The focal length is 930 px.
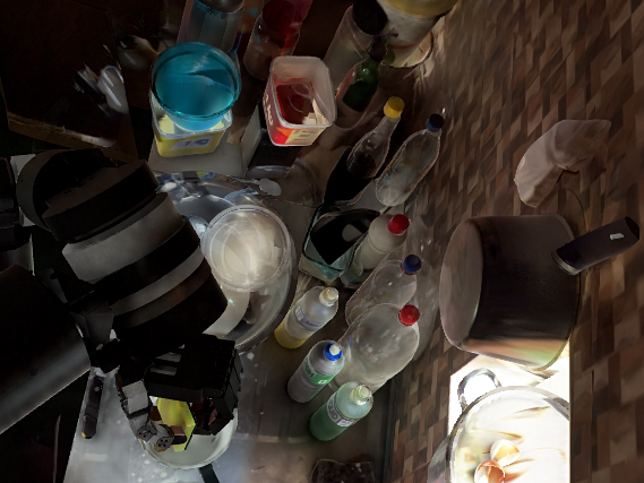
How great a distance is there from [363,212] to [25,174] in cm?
70.5

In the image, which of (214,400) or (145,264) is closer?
(145,264)

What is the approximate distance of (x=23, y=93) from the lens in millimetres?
2277

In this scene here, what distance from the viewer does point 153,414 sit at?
162.9 cm

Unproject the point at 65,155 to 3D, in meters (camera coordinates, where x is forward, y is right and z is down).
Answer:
(1.092, -0.297, -0.100)

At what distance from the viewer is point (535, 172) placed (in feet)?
3.841

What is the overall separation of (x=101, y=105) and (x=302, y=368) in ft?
3.463

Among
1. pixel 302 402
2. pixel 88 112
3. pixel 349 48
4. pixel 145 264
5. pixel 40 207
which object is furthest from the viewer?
pixel 88 112

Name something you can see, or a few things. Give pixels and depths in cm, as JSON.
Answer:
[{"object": "teal plastic container", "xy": [187, 80], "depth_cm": 176.5}, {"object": "white bucket", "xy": [406, 11], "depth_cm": 175.3}]

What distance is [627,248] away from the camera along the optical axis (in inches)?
37.14

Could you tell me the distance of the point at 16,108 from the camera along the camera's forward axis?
2257mm

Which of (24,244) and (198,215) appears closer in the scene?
(24,244)

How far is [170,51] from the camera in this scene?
5.566 feet

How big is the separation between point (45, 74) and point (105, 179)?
4.662ft

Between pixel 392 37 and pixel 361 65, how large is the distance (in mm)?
101

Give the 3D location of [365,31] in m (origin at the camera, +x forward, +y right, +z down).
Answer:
(1.798, 0.084, -0.411)

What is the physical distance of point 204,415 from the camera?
5.018ft

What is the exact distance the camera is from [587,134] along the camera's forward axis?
105.9 cm
